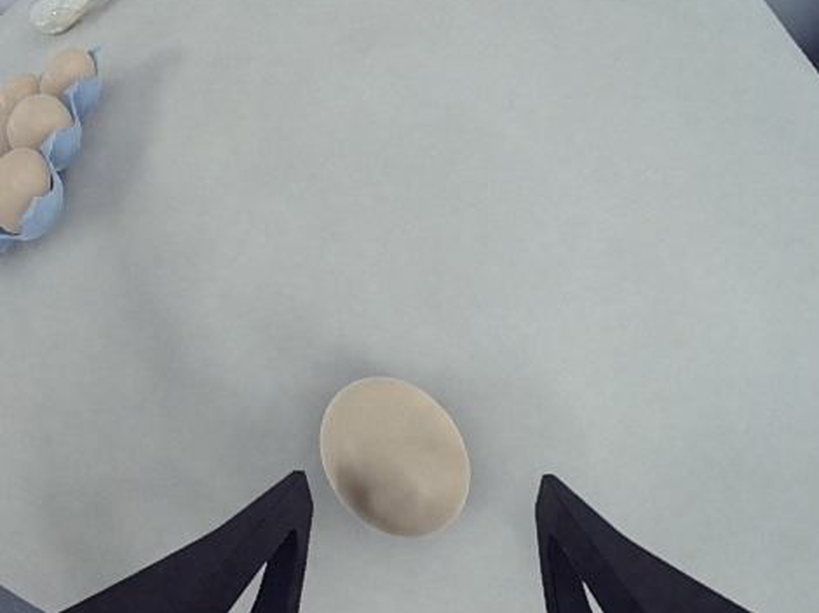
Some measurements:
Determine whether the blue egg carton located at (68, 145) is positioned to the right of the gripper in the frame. Nope.
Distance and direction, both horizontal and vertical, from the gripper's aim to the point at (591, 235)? 6.7 cm to the right and 4.6 cm up to line up with the point at (591, 235).
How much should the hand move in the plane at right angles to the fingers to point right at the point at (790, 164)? You'd go 22.4 cm to the right and 9.8 cm up.
